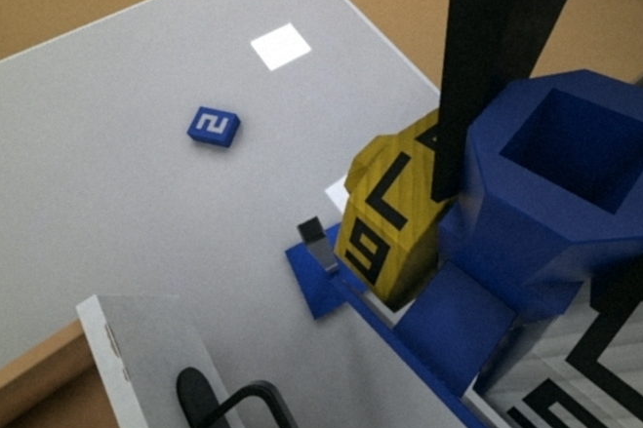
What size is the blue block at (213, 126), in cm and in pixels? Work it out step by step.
Physical span ≈ 5.2 cm
Edge pixels: (192, 122), (235, 131)
Span in the image = √((235 - 192)² + (131 - 122)²) = 44 px
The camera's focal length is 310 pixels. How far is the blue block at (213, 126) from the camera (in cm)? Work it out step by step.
Distance = focal length × physical span / span in the image = 310 × 5.2 / 44 = 36.6 cm
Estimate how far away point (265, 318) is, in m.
0.312
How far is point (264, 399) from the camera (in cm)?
15.8
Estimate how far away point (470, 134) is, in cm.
4.1
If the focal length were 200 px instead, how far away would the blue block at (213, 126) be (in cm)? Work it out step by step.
Distance = focal length × physical span / span in the image = 200 × 5.2 / 44 = 23.6 cm
